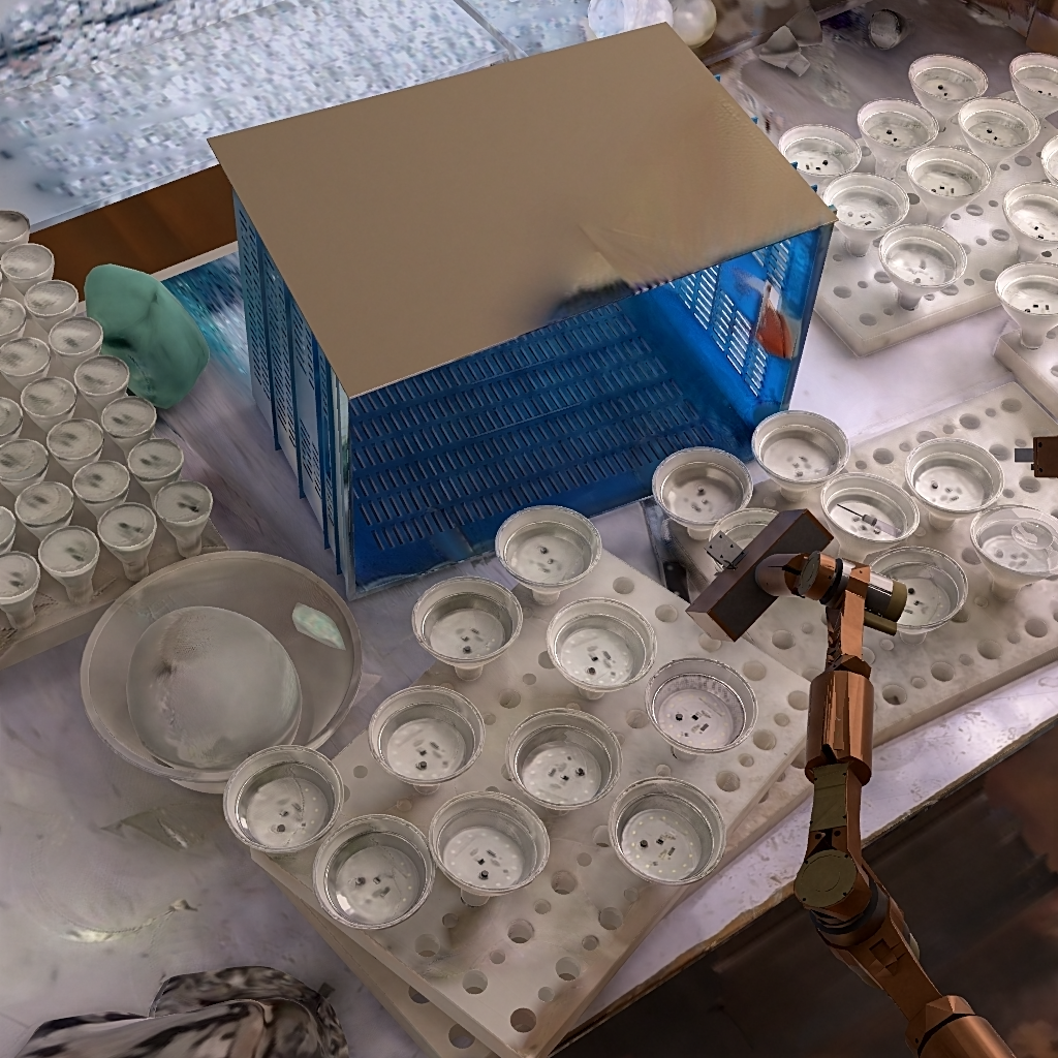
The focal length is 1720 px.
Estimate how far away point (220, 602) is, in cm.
196.3
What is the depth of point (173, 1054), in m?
1.60
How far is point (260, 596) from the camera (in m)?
1.96
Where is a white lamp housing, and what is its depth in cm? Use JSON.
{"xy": [714, 707], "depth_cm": 183.3}
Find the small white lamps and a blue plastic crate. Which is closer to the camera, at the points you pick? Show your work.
Small white lamps: pixel (80, 336), depth ≈ 205.9 cm
Blue plastic crate: pixel (466, 242), depth ≈ 186.1 cm
Comparison: 186.1 < 205.9
Answer: blue plastic crate
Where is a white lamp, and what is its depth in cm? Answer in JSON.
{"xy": [864, 209], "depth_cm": 242.8}
